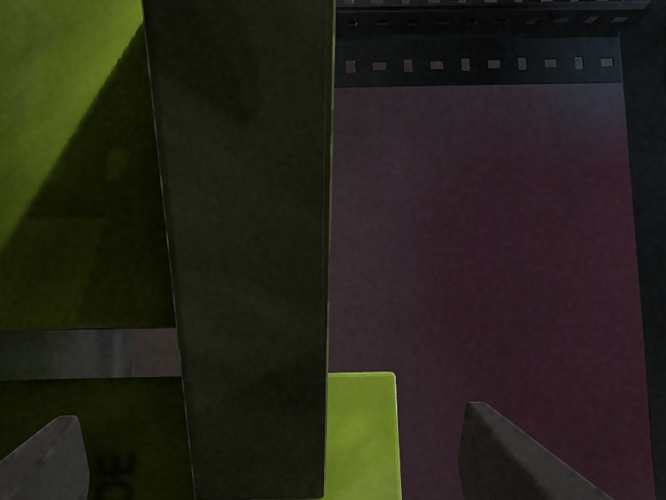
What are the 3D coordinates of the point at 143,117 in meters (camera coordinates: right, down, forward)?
(-0.057, -0.039, 0.196)

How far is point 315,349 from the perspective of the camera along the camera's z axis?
159mm

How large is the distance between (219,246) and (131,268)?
0.190 ft

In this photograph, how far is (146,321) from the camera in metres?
0.190

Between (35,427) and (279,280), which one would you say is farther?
(35,427)

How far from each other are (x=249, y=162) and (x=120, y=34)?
9.2 cm

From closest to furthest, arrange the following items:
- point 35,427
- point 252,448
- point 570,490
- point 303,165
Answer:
1. point 570,490
2. point 303,165
3. point 252,448
4. point 35,427

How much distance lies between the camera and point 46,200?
0.628ft

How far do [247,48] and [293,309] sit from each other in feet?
0.195

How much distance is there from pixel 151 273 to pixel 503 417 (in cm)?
12.1

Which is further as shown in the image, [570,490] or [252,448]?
[252,448]

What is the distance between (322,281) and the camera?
0.150 m

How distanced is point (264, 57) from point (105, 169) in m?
0.088

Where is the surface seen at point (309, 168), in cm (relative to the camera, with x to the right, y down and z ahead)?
(-0.5, -1.7, 13.7)

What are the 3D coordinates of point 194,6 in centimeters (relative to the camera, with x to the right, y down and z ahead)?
(-2.5, -4.4, 12.0)

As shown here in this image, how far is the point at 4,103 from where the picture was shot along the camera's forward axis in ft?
0.636

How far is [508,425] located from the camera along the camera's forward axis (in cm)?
9.7

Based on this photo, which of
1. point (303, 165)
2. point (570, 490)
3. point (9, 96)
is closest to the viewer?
point (570, 490)

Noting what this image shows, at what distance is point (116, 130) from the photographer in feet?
0.640

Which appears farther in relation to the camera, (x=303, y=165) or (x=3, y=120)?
(x=3, y=120)

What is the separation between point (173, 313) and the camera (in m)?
0.191

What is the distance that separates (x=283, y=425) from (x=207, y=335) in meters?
0.033

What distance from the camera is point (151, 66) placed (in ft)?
0.410
